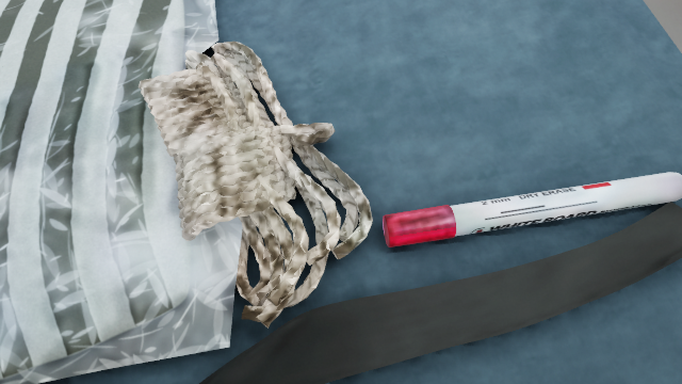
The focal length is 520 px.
What's the z-distance of the point at (358,223) from the camera? Round it. ~26 cm
What's the z-distance of the point at (289,213) from the camera? Round it. ~23 cm
What's the z-distance of the point at (67,198) from the camera? Round it. ~24 cm
What's the z-distance of the point at (450,252) from the camera? Round it. ~25 cm
What's the z-distance of the point at (411,236) from the camera? Round it. ~24 cm
